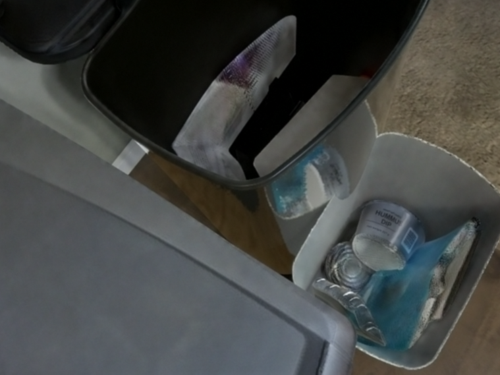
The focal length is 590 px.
1. Depth check: which is nearer the camera, the plastic tub or the blue plastic trash at [429, 295]?
a. the plastic tub
b. the blue plastic trash
b.
2. Would a 190 millimetres slot accommodate the plastic tub widthwise?
a. No
b. Yes
b.
